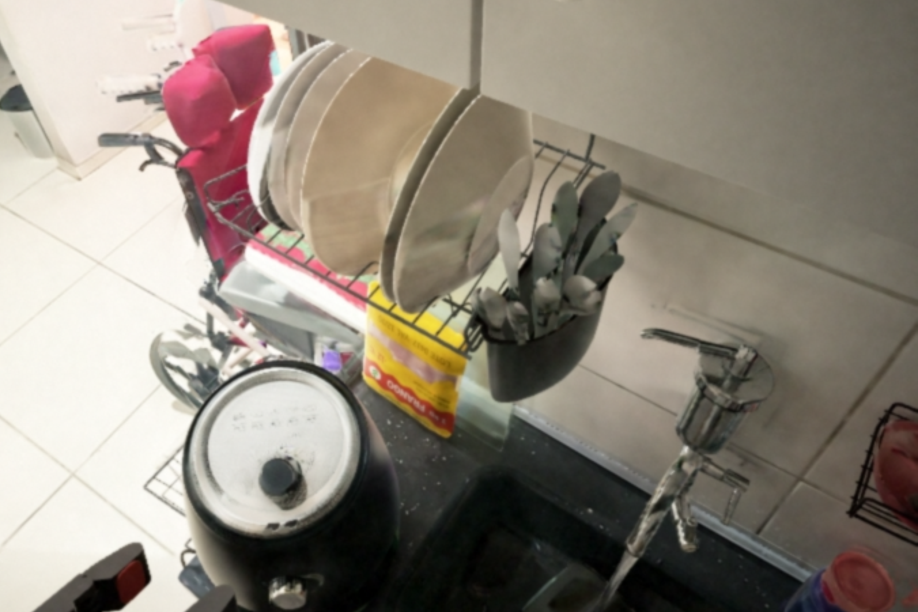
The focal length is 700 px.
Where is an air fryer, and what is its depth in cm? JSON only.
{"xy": [263, 438], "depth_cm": 82.3}
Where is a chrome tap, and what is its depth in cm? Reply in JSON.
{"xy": [735, 389], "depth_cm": 72.9}
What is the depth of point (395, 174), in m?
0.621
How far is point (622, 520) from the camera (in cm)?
103.8
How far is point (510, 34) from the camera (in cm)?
26.6
